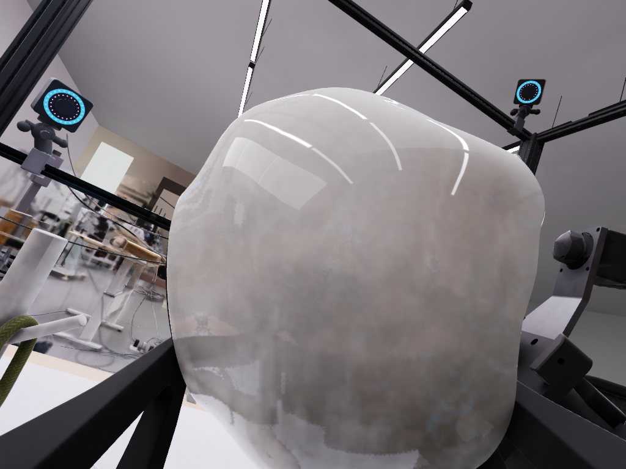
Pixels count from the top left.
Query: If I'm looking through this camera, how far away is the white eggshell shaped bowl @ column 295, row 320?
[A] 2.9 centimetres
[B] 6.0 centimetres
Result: B
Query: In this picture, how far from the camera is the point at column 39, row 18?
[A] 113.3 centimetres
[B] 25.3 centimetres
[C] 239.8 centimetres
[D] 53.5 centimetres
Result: A
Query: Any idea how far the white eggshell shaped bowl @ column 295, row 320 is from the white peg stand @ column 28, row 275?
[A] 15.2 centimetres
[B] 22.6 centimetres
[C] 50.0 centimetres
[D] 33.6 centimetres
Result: B
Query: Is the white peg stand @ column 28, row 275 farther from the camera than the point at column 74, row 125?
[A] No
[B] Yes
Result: A
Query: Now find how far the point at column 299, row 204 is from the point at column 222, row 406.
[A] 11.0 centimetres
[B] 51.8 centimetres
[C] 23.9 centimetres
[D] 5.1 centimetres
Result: D
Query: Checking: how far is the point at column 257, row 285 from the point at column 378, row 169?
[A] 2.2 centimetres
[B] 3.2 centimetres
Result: B
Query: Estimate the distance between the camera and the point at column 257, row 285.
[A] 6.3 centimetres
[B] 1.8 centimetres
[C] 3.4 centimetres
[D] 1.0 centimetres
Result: A
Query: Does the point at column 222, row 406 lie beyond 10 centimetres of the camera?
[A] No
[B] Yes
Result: A
